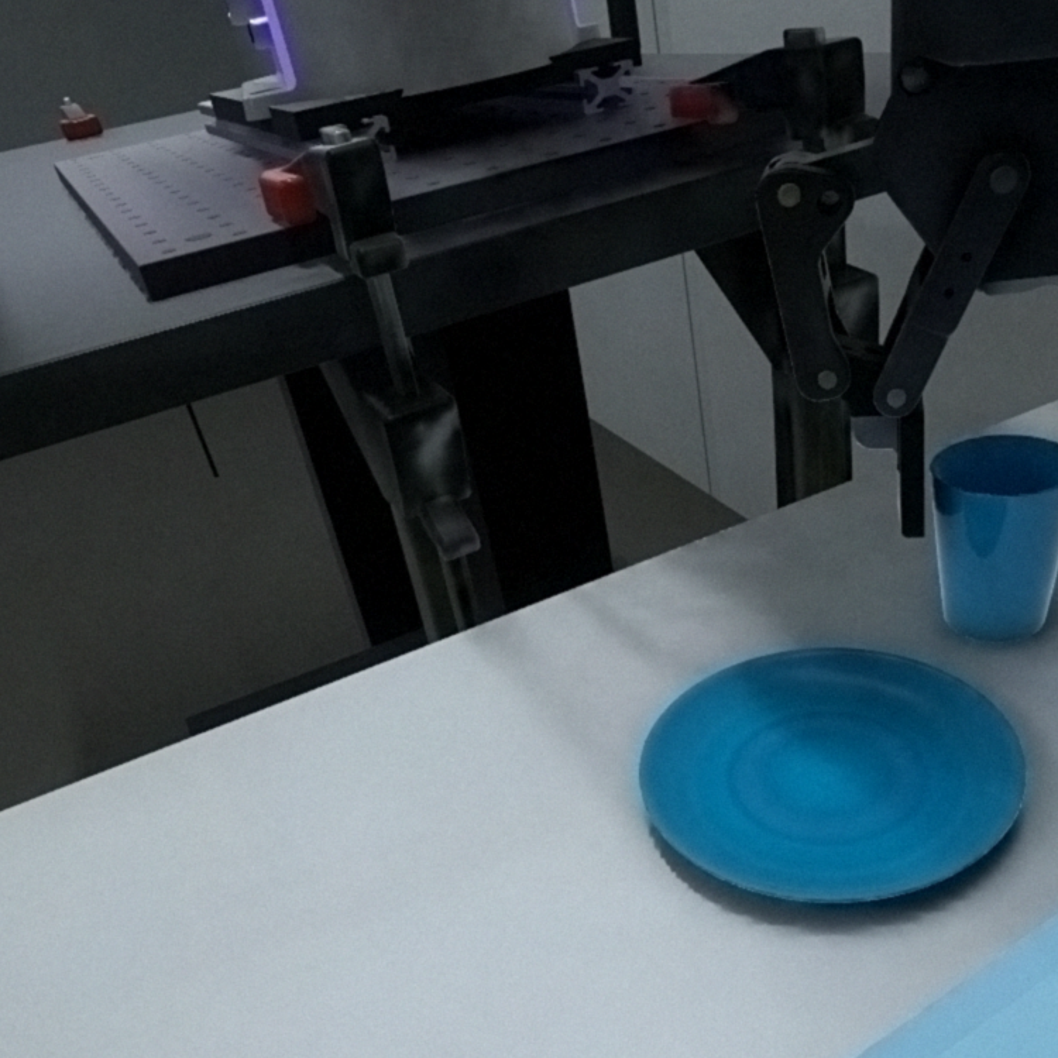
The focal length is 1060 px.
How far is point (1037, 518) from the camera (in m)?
0.293
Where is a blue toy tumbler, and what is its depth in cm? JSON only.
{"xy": [1030, 501], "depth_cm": 28.9}
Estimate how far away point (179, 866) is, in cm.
29.3
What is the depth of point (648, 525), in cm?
182.4
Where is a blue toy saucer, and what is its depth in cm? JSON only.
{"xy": [842, 756], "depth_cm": 28.5}
